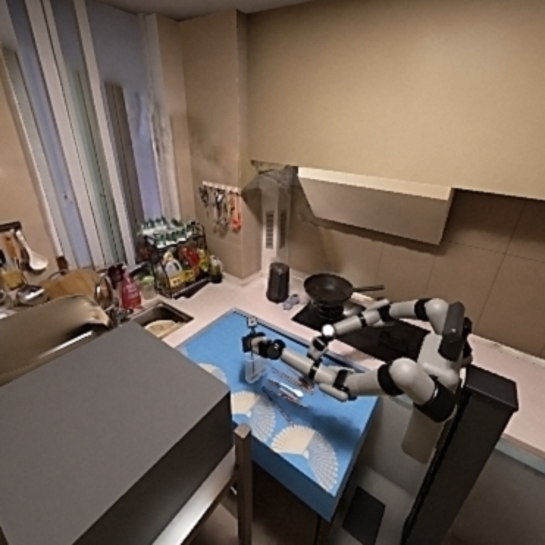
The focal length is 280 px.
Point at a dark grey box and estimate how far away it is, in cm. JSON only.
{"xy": [100, 476], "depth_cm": 43.7}
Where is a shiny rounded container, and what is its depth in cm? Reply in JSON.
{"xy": [53, 329], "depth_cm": 71.3}
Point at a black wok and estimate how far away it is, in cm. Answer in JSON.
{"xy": [319, 285], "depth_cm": 187.6}
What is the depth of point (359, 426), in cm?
115.5
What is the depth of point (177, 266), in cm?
183.3
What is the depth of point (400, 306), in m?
1.14
